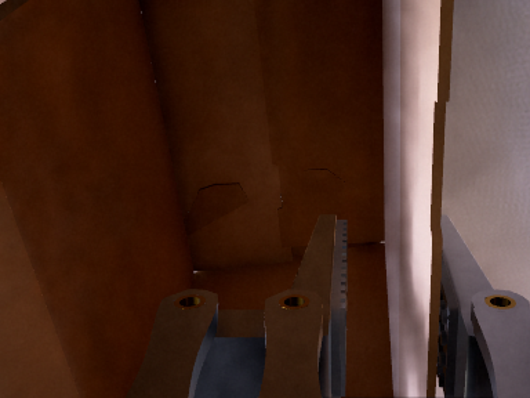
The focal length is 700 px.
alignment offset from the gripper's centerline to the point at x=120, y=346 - left 9 centimeters and down 5 centimeters
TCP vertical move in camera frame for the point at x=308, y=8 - up
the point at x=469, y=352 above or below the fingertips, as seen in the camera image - below
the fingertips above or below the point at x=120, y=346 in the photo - above
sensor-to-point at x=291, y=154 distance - 32 centimeters
